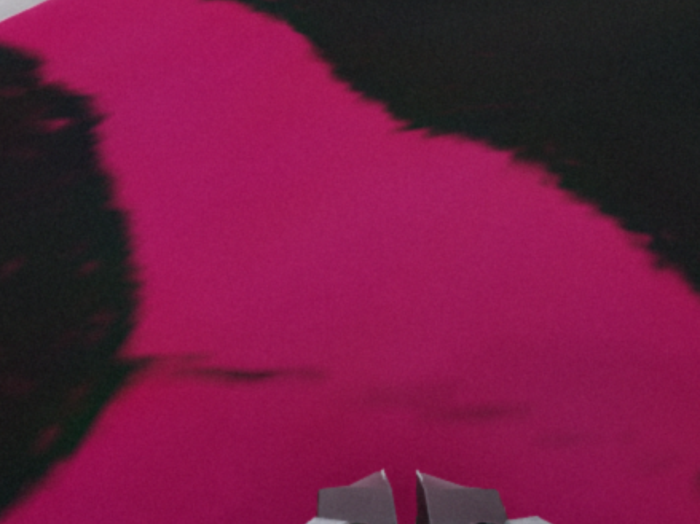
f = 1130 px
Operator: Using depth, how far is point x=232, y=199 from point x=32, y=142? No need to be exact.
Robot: 5 cm.
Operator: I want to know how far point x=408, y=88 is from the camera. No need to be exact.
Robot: 31 cm.
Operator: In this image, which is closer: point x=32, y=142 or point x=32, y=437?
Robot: Point x=32, y=437.
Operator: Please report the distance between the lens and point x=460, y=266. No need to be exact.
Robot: 28 cm.
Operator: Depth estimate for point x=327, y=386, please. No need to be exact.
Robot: 26 cm.
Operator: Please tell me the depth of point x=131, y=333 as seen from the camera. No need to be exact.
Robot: 26 cm.
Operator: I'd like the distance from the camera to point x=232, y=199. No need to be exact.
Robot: 28 cm.
